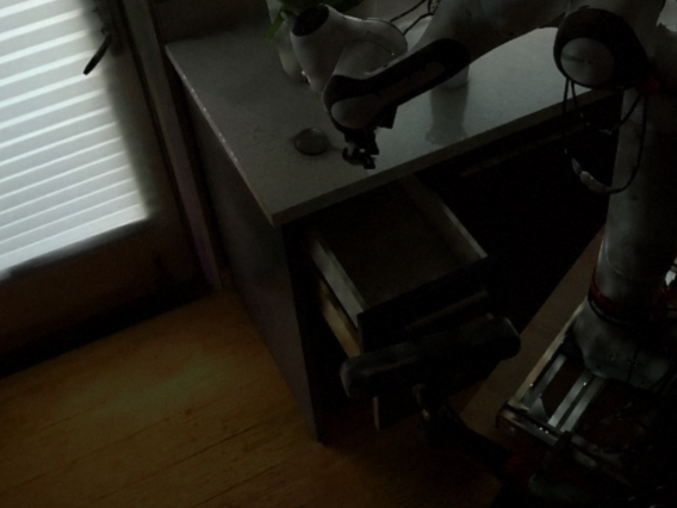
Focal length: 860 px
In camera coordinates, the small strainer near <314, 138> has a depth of one hundred seventy-one centimetres.
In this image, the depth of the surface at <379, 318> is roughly one hundred fifty-two centimetres.
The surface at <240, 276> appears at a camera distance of two hundred forty-eight centimetres.
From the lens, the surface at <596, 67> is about one hundred four centimetres away.
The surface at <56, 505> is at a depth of two hundred twenty-six centimetres.
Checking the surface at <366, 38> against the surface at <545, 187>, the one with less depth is the surface at <366, 38>.
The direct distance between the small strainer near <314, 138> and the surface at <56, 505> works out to one hundred twenty-three centimetres.
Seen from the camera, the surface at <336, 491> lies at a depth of two hundred twenty-three centimetres.
